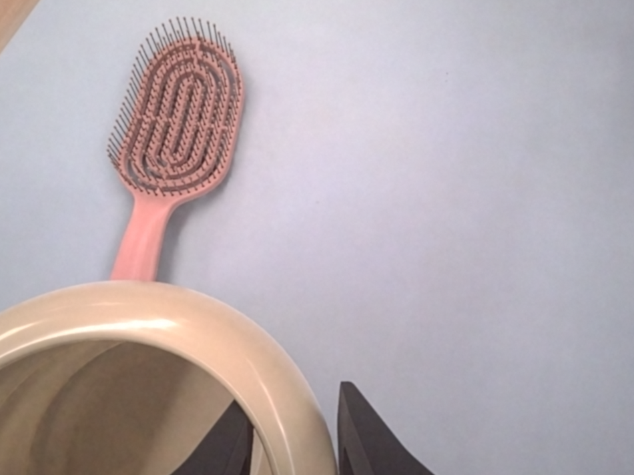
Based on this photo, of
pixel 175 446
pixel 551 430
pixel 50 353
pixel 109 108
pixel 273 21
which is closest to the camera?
pixel 50 353

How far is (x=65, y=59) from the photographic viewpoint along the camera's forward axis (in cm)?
30.3

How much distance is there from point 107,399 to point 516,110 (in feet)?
1.00

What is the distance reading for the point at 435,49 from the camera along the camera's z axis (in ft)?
1.06

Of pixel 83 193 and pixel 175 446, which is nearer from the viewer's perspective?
pixel 175 446

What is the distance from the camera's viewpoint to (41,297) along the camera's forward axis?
0.315 feet

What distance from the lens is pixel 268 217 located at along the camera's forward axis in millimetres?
271

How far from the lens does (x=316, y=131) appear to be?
0.29 m

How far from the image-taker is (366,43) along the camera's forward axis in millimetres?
321

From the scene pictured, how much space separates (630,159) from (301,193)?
0.746 feet

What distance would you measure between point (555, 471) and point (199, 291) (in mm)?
219

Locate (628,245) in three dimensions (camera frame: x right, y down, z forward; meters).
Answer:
(0.199, 0.005, 0.277)

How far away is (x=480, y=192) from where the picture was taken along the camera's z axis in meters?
0.28

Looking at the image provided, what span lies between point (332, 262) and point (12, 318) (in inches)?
7.40

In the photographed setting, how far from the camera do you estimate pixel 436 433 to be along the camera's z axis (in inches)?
9.21

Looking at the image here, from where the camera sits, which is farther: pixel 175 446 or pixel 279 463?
pixel 175 446

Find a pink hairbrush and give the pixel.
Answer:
(140, 254)

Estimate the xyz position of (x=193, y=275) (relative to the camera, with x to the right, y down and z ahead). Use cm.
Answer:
(-7.4, 2.3, 25.6)
